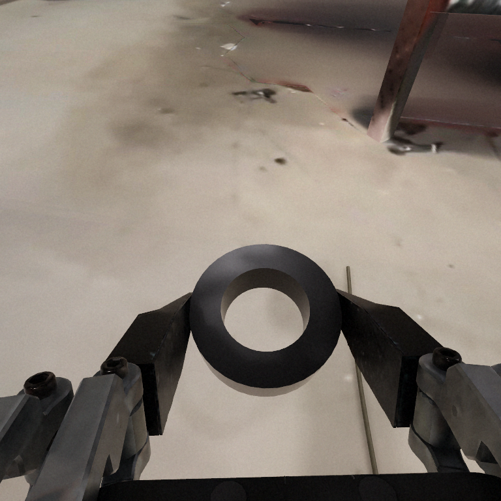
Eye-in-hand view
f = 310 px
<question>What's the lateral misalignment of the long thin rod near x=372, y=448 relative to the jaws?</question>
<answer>13.6 centimetres right</answer>
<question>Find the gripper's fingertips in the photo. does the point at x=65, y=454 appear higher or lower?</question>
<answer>Lower</answer>
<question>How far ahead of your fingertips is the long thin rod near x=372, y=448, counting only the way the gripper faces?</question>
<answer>Approx. 15.5 centimetres</answer>
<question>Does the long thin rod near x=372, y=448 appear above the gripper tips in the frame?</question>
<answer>No</answer>
